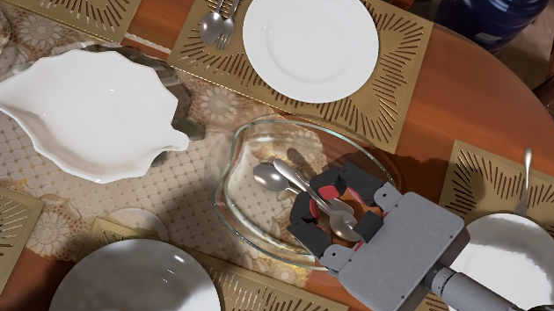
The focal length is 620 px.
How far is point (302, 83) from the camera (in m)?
1.160
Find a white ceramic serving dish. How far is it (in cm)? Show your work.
Pixel: (98, 116)
Endpoints: (58, 55), (133, 177)
Size in the image = √((133 − 58)² + (177 − 55)²) = 143 px
Actual size ≈ 23.7 cm
Distance = focal length × actual size ÷ size in the image = 620 × 23.7 ÷ 143 = 102.8 cm
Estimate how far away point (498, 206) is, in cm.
120.9
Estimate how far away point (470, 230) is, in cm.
115.9
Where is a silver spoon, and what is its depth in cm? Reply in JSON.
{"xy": [343, 218], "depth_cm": 107.5}
